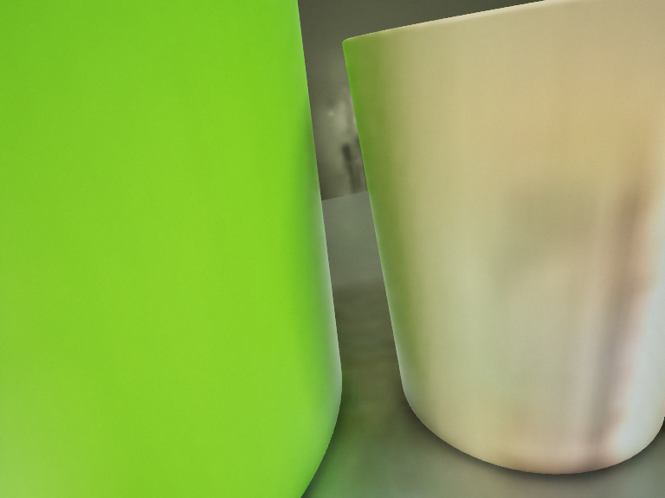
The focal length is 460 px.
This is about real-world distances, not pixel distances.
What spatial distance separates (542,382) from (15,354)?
131 mm

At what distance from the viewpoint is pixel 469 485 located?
15.2cm

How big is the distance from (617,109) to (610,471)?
0.385 feet

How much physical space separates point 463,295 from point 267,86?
0.08 metres

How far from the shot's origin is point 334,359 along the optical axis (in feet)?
0.61

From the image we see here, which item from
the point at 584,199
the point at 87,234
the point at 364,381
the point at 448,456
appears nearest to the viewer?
the point at 87,234

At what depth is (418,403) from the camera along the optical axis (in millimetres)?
175

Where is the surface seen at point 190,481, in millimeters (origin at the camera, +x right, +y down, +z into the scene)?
(-35, 58, 114)

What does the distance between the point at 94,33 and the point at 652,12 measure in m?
0.10

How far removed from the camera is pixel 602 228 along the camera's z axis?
0.365 ft

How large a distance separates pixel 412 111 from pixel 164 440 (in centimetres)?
10.0

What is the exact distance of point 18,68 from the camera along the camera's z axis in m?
0.07

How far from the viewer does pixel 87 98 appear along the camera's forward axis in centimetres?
8.0

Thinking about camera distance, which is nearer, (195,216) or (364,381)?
(195,216)

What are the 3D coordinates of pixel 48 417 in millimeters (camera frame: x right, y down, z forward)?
(-54, 32, 88)

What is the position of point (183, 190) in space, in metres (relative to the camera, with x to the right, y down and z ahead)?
(-0.032, -0.012, 0.098)

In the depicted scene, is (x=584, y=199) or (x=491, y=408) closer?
(x=584, y=199)

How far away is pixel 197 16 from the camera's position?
9.5cm

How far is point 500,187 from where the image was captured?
11.2cm

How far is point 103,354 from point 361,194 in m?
0.40

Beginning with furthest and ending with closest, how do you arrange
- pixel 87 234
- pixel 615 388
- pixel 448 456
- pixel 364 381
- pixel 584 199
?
pixel 364 381
pixel 448 456
pixel 615 388
pixel 584 199
pixel 87 234

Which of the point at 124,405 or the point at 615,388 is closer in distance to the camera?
the point at 124,405

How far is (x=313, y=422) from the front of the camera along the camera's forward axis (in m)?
0.16
